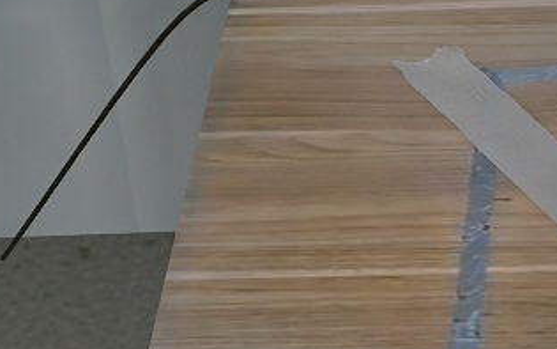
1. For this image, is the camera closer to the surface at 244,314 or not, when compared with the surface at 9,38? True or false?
True.
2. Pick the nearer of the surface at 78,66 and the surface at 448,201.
The surface at 448,201.
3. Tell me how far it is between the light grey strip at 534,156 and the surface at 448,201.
8 centimeters.
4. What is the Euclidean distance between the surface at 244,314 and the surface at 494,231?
19 centimeters.
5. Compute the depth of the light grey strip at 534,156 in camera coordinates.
243 centimeters.
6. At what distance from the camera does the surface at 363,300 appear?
231 centimeters.
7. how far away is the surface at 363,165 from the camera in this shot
244 centimeters.
